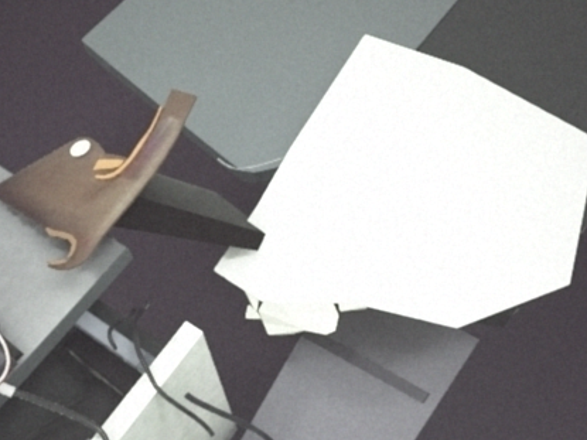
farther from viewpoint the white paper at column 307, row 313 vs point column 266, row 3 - Point column 266, row 3.
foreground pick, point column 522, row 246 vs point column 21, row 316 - Point column 21, row 316.
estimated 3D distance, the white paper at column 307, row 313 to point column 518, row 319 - 840 mm.
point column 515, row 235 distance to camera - 569 mm.
